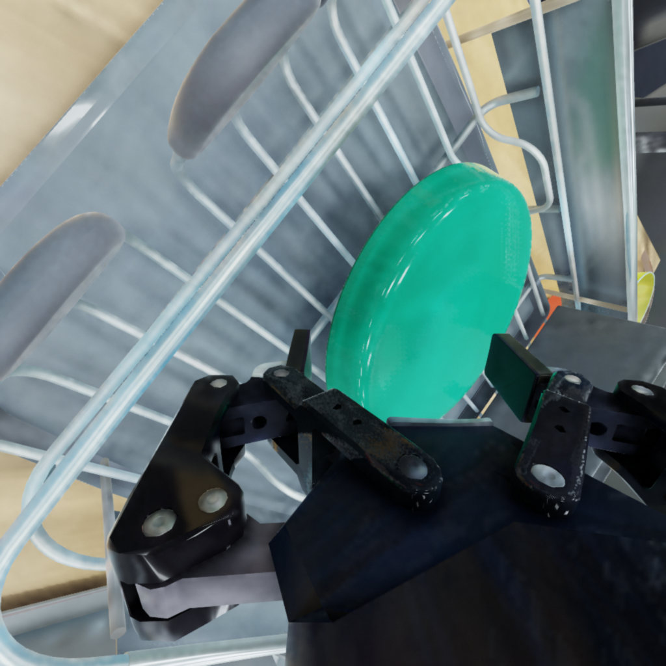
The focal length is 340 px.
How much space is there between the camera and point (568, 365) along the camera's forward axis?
30.4cm

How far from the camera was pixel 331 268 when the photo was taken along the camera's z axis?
0.712 ft

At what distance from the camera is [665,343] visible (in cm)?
27.0

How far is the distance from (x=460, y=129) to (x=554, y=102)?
2.11 inches

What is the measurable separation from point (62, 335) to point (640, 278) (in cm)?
64.0

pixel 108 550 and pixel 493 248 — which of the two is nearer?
pixel 108 550

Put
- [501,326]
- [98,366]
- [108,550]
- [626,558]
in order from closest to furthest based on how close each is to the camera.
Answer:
[626,558], [108,550], [98,366], [501,326]

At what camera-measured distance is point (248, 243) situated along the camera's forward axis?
87 mm

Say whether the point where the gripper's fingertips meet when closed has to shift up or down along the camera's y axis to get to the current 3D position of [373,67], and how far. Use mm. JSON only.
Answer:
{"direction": "up", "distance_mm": 99}

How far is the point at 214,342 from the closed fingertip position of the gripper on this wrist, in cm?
9.9

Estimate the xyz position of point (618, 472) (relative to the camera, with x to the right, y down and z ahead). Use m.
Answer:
(0.091, 0.044, 0.110)

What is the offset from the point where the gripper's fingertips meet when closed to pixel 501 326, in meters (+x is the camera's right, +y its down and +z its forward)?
(0.099, -0.009, 0.094)

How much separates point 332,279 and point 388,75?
133 millimetres

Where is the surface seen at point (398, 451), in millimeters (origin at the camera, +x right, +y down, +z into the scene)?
(14, 26, 75)

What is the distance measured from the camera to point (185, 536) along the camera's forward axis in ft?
0.200

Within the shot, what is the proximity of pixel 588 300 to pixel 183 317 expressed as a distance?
0.363 metres

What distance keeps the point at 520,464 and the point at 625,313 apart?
33.1 cm

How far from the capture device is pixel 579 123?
199 millimetres

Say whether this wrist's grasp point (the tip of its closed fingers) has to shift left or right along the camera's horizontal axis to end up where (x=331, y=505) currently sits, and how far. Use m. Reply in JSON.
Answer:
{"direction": "left", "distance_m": 0.030}

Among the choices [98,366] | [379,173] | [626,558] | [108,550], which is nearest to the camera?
[626,558]

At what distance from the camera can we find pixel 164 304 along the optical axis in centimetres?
17.3

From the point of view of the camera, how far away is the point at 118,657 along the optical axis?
0.111 meters

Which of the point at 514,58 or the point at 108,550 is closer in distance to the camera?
the point at 108,550

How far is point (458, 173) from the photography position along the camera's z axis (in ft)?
0.565

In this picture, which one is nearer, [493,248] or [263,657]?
[493,248]

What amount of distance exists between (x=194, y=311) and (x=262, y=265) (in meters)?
0.113

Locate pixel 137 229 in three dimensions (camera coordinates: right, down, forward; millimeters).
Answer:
(-89, -47, 157)
